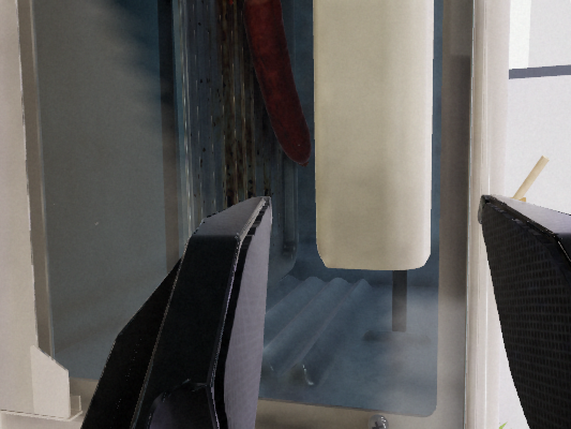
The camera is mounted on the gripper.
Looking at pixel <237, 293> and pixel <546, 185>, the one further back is pixel <546, 185>.
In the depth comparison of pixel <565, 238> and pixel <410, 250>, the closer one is pixel <565, 238>.
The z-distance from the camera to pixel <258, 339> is 3.6 in.
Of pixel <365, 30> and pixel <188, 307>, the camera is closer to pixel <188, 307>.
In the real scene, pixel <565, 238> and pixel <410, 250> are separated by 1.6 in, point to point.
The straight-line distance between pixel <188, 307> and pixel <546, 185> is 36.4 in.
